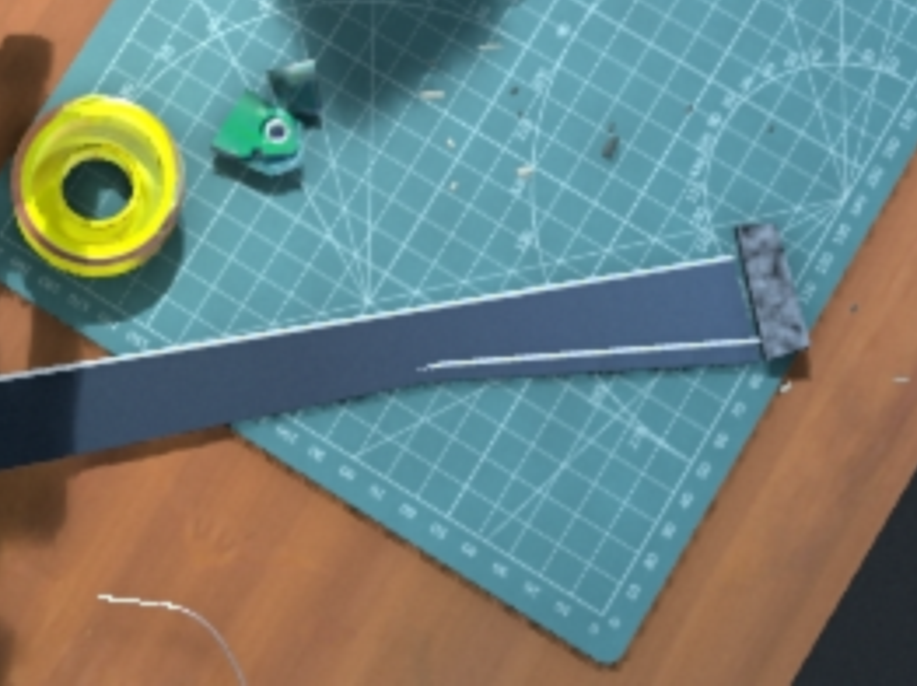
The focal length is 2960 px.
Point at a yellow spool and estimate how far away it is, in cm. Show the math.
Location: (33, 173)
Edges: (98, 95), (98, 276)
Apparent size = 276 − 95 = 181 px
Actual size ≈ 5.3 cm
Depth = focal length × actual size ÷ apparent size = 2960 × 5.3 ÷ 181 = 86.7 cm
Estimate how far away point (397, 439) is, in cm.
83.8
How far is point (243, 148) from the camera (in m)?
0.85
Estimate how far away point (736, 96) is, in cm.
86.2
